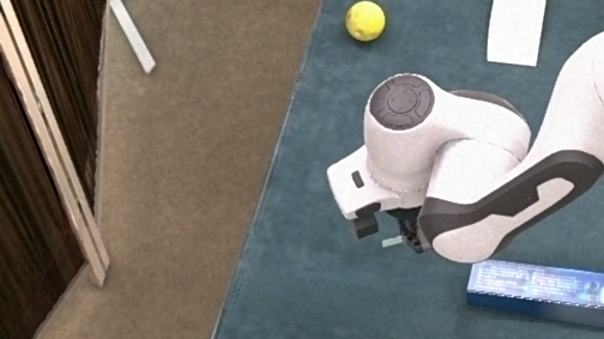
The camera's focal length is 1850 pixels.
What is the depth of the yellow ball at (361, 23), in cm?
243.4
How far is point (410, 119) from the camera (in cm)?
194.8
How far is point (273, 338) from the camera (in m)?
2.299
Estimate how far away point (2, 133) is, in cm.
261.0
